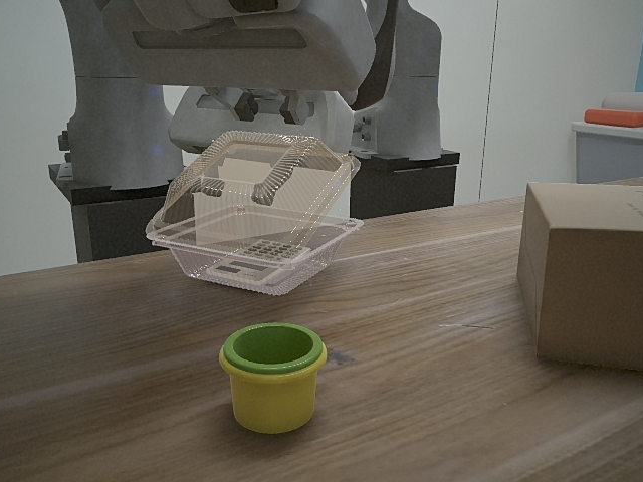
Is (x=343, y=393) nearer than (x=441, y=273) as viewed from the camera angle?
Yes

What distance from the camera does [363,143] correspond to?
1.07 metres

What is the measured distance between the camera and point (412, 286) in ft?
1.57

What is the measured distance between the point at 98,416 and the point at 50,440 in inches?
1.01

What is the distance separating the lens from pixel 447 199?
106.3cm

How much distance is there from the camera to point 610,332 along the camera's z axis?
34.7 centimetres

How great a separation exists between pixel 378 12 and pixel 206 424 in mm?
523

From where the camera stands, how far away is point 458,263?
535mm

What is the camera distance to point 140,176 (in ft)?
2.49

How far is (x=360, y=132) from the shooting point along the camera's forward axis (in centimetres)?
107.6

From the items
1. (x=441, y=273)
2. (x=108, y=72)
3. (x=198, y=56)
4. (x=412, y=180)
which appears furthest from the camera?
(x=412, y=180)

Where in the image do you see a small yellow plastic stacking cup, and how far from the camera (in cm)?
(271, 406), 28.2 cm

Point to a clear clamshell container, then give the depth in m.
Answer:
[229,205], 0.430 m

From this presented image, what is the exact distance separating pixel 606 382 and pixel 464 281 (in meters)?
0.17

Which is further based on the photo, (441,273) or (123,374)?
(441,273)

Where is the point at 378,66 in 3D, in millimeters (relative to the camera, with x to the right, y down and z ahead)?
(65, -199, 658)

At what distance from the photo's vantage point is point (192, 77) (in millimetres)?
437

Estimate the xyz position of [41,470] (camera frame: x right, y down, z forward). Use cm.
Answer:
(-12.7, 10.4, 26.2)

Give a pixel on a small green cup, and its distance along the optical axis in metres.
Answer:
[265,351], 0.319 metres
